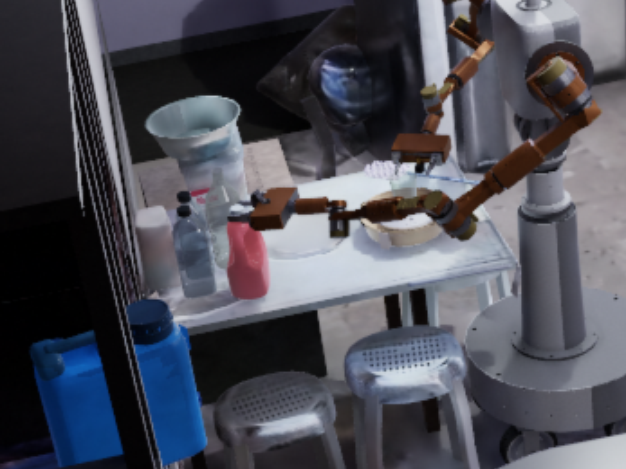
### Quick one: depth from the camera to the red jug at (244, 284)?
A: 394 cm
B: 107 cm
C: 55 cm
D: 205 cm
A

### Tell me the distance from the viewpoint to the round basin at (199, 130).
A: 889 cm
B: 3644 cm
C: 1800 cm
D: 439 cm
D

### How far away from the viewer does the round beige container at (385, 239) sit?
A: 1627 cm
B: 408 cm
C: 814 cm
B

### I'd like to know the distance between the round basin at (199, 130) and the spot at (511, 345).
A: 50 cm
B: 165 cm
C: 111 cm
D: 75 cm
C

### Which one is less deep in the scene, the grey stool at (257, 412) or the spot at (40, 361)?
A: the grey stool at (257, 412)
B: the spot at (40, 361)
B

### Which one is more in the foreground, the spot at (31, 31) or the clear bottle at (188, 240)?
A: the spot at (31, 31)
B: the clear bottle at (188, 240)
A

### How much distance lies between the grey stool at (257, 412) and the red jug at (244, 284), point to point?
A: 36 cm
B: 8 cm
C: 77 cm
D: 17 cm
A

